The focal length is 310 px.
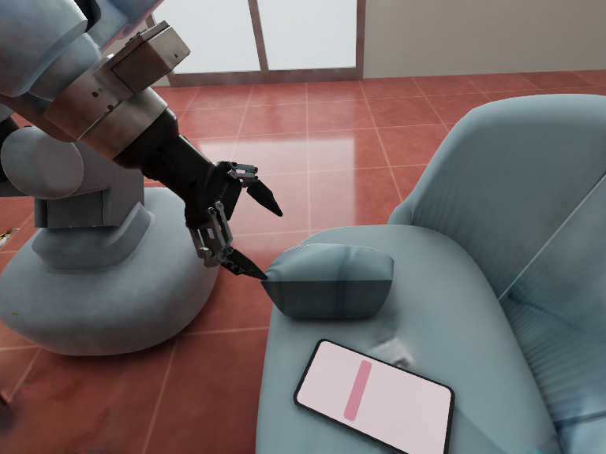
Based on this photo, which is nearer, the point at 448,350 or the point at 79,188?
the point at 448,350

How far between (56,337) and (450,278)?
960 millimetres

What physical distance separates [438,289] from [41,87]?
495mm

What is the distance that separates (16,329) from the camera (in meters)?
0.858

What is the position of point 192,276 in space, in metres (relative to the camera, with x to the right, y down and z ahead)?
(-0.311, 0.143, 0.928)

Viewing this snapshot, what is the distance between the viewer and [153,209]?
1.063 meters

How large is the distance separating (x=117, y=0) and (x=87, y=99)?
0.102m

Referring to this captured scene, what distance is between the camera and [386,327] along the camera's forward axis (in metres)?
0.424

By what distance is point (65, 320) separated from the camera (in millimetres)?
822

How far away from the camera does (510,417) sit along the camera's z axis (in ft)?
1.079

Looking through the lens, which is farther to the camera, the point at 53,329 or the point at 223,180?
the point at 53,329

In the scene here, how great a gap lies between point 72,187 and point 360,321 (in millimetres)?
668

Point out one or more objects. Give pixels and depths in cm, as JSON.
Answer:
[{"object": "light blue cushion", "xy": [335, 284], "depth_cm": 38.1}, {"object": "smartphone", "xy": [355, 389], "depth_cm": 36.4}]

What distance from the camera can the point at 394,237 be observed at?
54.1 cm

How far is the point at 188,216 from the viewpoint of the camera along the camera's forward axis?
321mm

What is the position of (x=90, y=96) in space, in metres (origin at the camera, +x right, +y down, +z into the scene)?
(-0.158, -0.099, 0.251)

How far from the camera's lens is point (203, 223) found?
317mm

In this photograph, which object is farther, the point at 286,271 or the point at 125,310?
the point at 125,310
